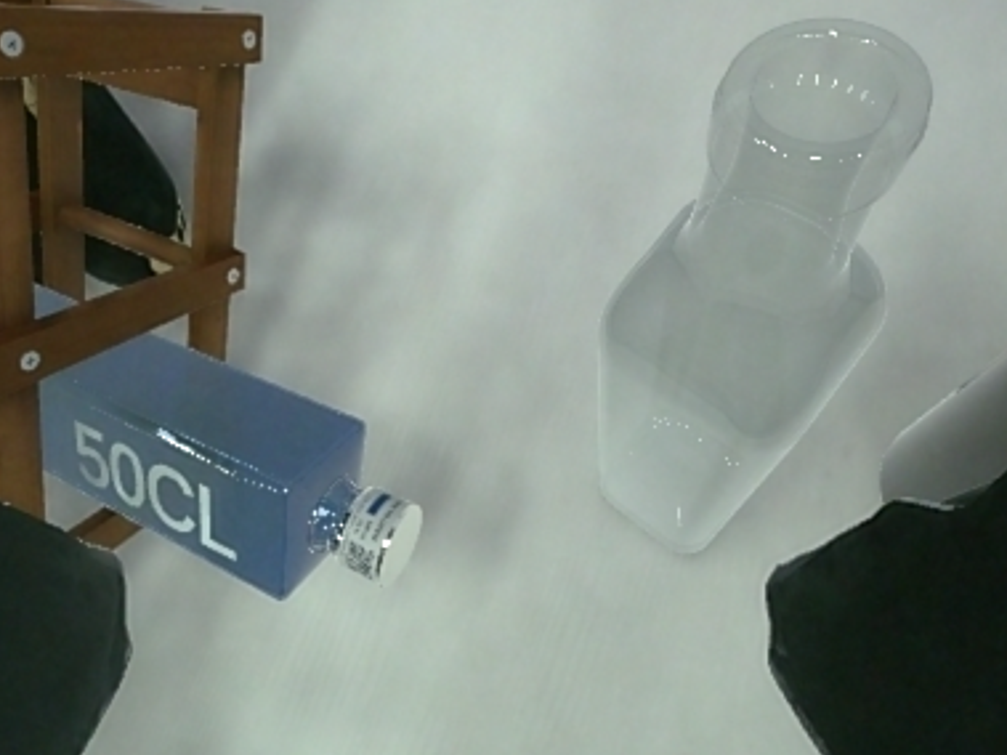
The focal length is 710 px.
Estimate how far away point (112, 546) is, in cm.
32.2
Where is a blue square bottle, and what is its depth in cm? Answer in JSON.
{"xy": [267, 442], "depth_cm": 27.8}
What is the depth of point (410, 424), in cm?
37.4
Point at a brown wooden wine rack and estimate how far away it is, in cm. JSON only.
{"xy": [6, 17], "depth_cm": 20.5}
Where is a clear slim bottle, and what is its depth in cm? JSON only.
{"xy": [676, 413], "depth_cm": 17.4}
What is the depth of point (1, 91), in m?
0.220
